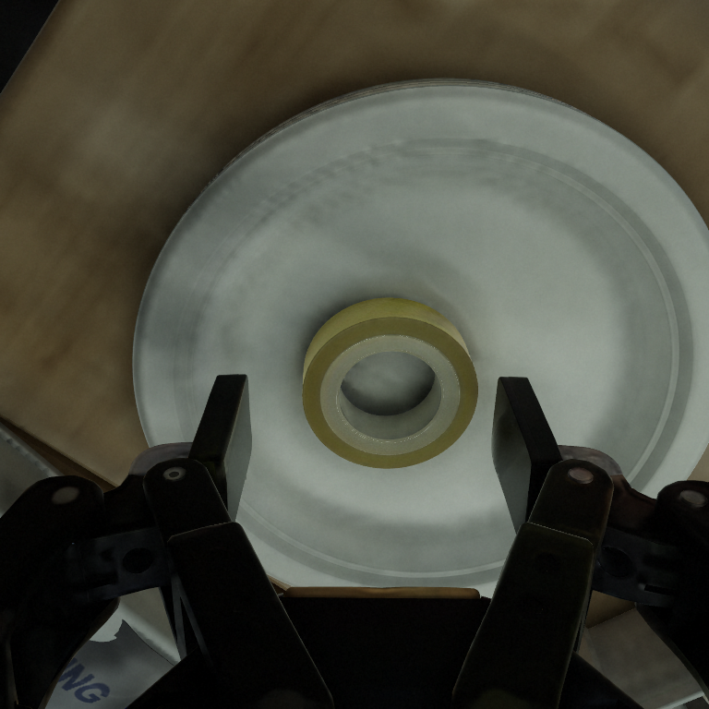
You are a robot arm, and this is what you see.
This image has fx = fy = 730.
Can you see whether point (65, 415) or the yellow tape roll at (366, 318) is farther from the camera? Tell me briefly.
Looks like point (65, 415).
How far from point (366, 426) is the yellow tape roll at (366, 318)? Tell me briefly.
Looks like 3.4 centimeters.
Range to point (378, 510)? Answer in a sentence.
The depth is 22.6 centimeters.
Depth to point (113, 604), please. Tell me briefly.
Estimated at 13.6 centimeters.
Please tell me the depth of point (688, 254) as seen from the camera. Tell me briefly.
17.2 centimeters.
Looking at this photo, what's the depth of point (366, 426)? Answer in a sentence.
I'd estimate 19.9 centimeters.
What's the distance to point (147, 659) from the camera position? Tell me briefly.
Around 22.8 centimeters.
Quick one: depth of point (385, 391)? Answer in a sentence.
It's 20.5 centimeters away.
